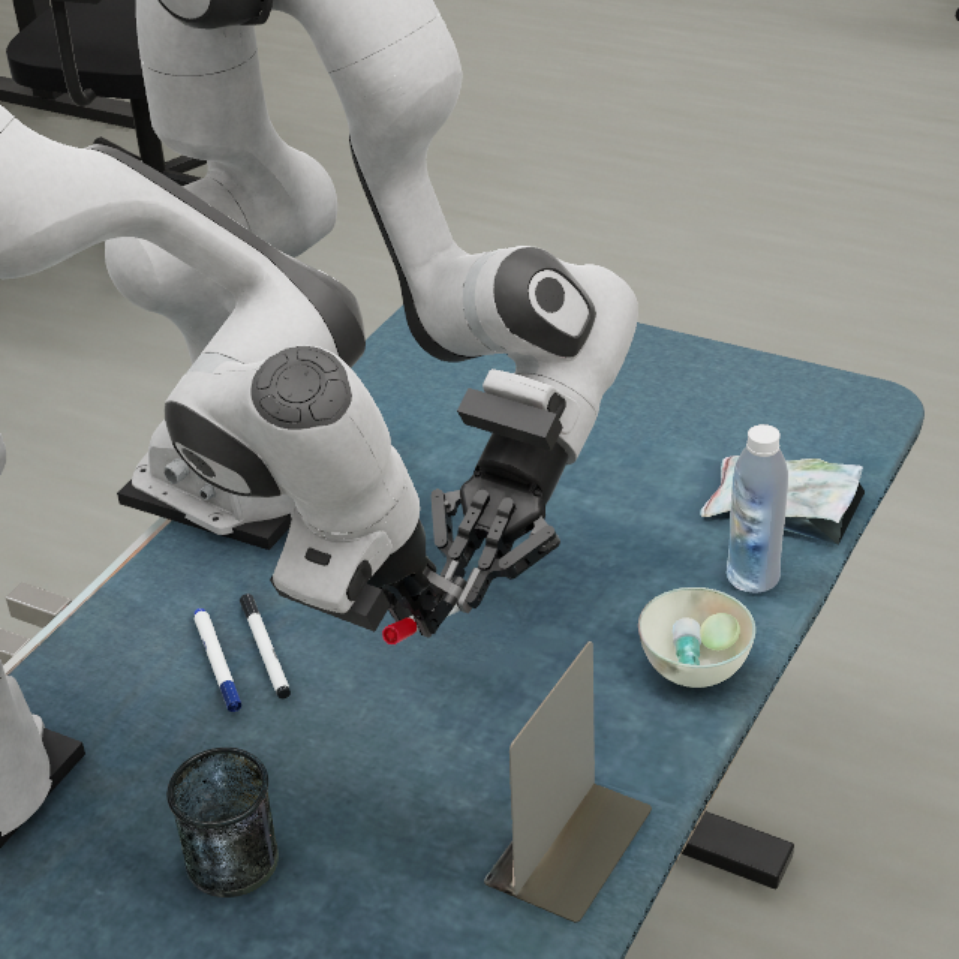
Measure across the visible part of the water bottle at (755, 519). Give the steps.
Real size ≈ 5.5 cm
Opposite edges: (729, 518), (784, 522)
Size in pixels = sqrt((784 - 729)^2 + (522 - 518)^2) = 55 px
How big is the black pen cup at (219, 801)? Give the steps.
Real size ≈ 13.0 cm
Opposite edges: (212, 749), (232, 897)
Size in pixels = sqrt((232 - 212)^2 + (897 - 749)^2) = 149 px
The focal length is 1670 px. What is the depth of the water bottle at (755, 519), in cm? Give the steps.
Depth = focal length * real size / size in pixels = 1670 * 5.5 / 55 = 167.0 cm
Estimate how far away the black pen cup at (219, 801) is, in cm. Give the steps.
Depth = focal length * real size / size in pixels = 1670 * 13.0 / 149 = 145.7 cm
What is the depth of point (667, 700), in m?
1.63
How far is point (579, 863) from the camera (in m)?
1.48
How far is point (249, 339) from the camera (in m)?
1.25
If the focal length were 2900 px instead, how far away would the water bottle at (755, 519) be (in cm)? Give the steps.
Depth = focal length * real size / size in pixels = 2900 * 5.5 / 55 = 290.0 cm
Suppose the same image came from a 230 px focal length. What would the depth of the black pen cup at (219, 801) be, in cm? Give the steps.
Depth = focal length * real size / size in pixels = 230 * 13.0 / 149 = 20.1 cm
